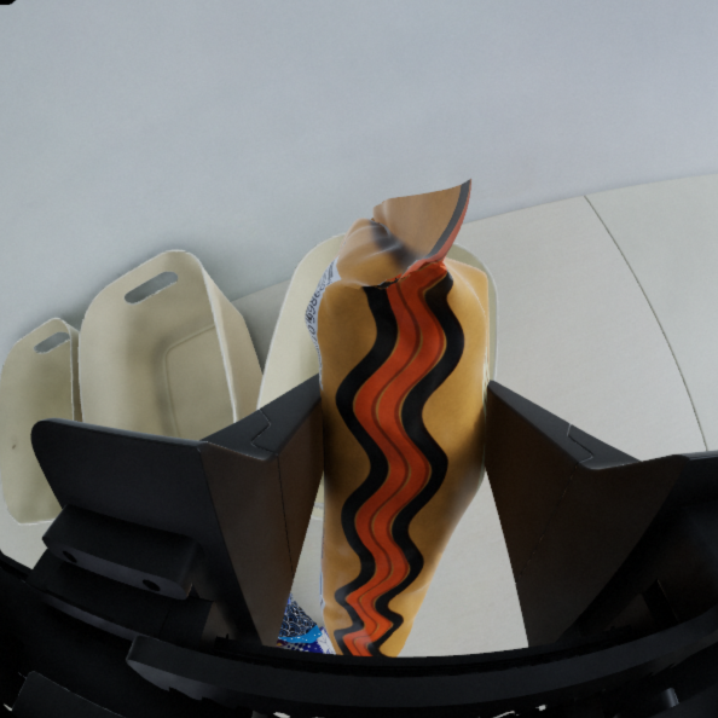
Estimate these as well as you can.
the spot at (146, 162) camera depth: 27.6 cm
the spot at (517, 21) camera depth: 22.5 cm
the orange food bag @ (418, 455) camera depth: 7.3 cm
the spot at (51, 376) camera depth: 46.0 cm
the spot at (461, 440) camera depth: 7.7 cm
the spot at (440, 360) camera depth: 6.8 cm
